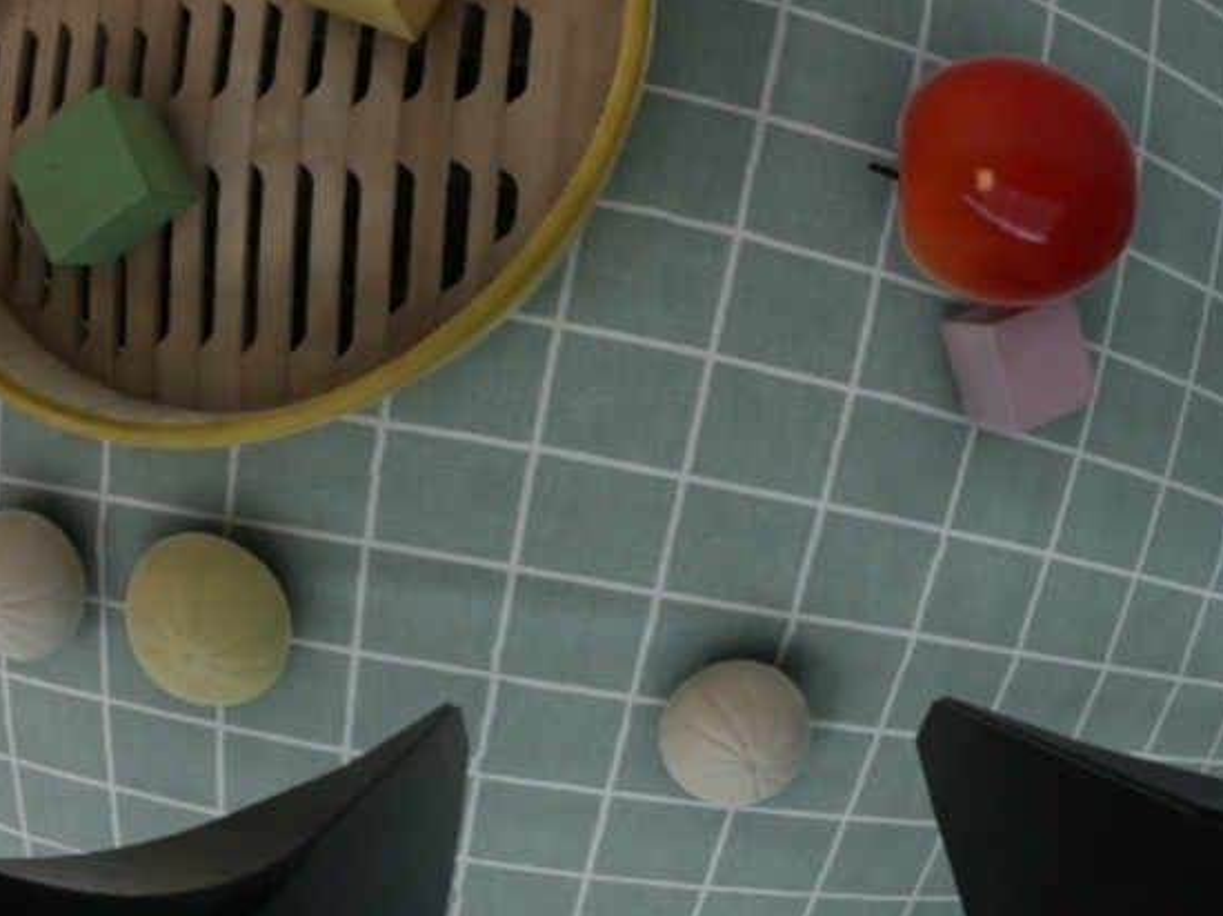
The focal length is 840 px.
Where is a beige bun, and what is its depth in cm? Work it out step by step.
Position in the image: (723, 714)
Edges: (682, 785), (789, 679)
Size in pixels = √((789 - 682)² + (785 - 679)²) = 151 px
Real size ≈ 4.8 cm
Distance = focal length × real size / size in pixels = 840 × 4.8 / 151 = 26.7 cm
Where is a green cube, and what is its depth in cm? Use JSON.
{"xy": [107, 138], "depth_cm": 16.4}
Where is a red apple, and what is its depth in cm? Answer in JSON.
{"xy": [1017, 132], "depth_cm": 16.7}
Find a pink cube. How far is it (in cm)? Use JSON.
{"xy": [1046, 352], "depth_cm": 22.3}
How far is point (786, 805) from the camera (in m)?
0.304
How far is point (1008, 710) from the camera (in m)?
0.299
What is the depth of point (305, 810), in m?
0.072
